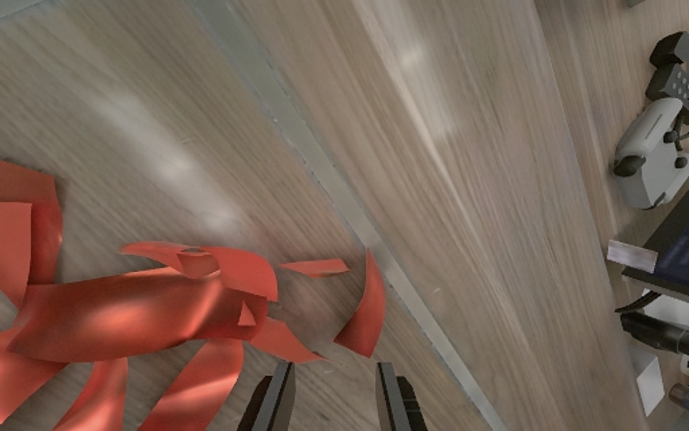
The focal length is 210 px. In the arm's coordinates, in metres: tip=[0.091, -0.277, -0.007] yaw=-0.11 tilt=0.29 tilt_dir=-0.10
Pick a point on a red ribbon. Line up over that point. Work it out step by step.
Red ribbon: pixel (224, 276)
Spot straight below the gripper: (309, 292)
Offset right in the image ≈ -0.061 m
Offset up in the image ≈ 0.028 m
Image right, in the arm's axes = (cos(yaw), sin(yaw)) = (cos(-0.11), sin(-0.11)) = (0.994, -0.110)
Image up, in the arm's axes = (-sin(yaw), cos(yaw)) = (0.110, 0.994)
Move = offset right × image right + offset up × image up = -0.061 × (0.994, -0.110) + 0.028 × (0.110, 0.994) = (-0.058, 0.035) m
New position = tip + move = (0.091, -0.277) + (-0.058, 0.035) = (0.033, -0.242) m
Length of the move = √((-0.058)² + 0.035²) = 0.068 m
Already lined up (within 0.02 m)? 0.068 ≥ 0.02, so no
